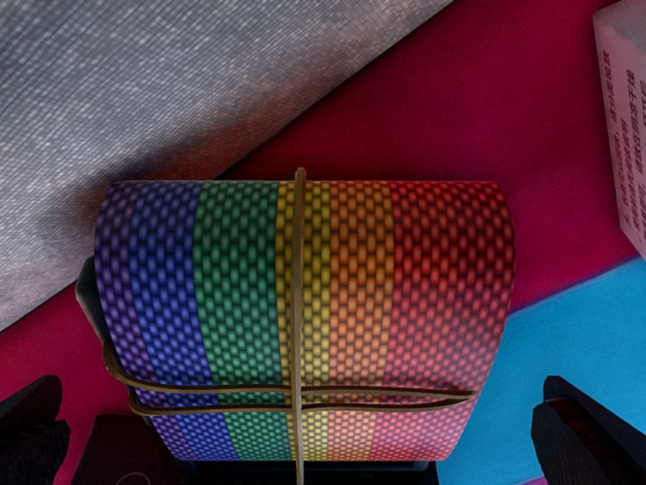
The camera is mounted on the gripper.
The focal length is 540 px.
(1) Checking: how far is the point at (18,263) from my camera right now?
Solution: around 82 mm
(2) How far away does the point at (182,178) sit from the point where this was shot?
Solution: around 84 mm
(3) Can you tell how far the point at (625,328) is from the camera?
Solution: around 114 mm
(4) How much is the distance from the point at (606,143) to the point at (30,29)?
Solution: around 81 mm
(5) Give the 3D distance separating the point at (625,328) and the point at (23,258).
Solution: around 115 mm
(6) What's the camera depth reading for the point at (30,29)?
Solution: around 45 mm
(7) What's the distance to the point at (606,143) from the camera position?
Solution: around 86 mm
